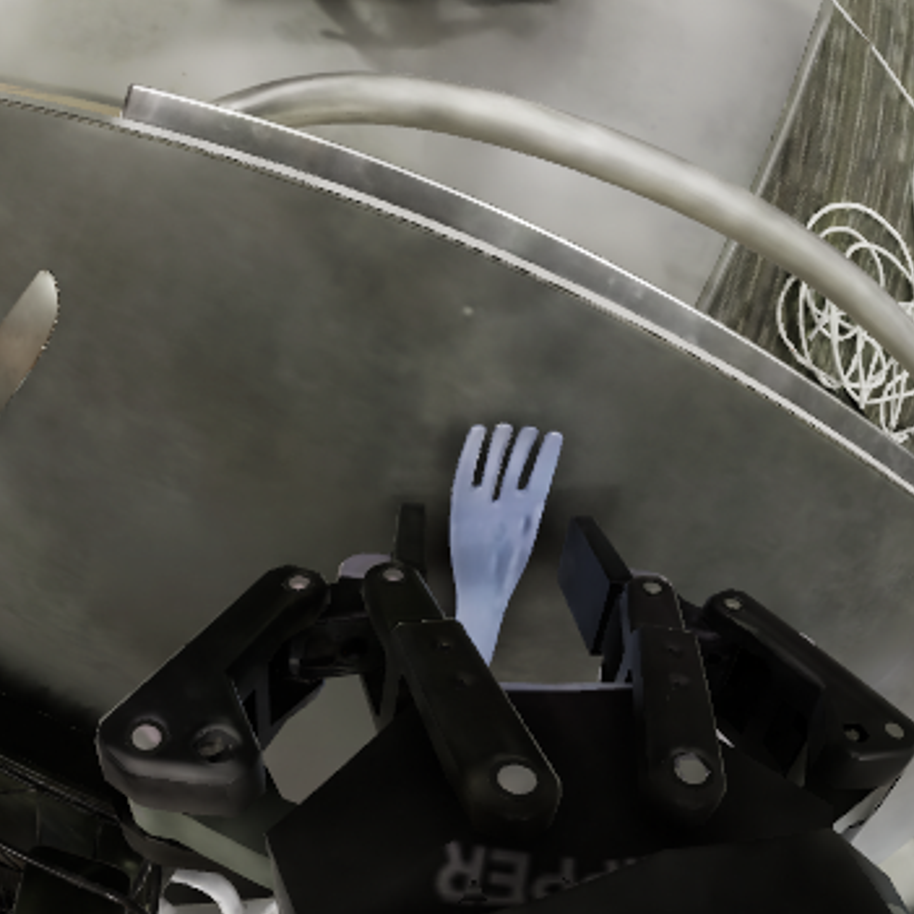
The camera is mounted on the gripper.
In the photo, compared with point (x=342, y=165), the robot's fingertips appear lower.
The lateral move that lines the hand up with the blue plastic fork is 0.002 m left.
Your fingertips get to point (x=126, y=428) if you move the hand 0.106 m left, 0.029 m up and 0.005 m forward.
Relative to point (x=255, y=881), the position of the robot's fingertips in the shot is higher.
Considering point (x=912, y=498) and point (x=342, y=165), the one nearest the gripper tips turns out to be point (x=342, y=165).
